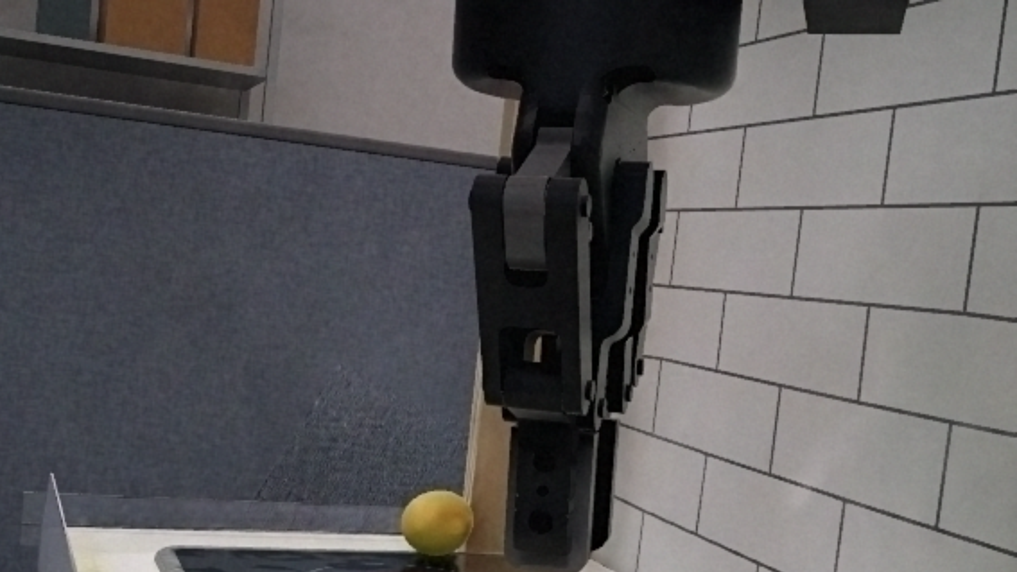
- I need the width of the yellow fruit.
- 35 millimeters
- I want to know how far the yellow fruit is from the camera.
- 600 millimeters
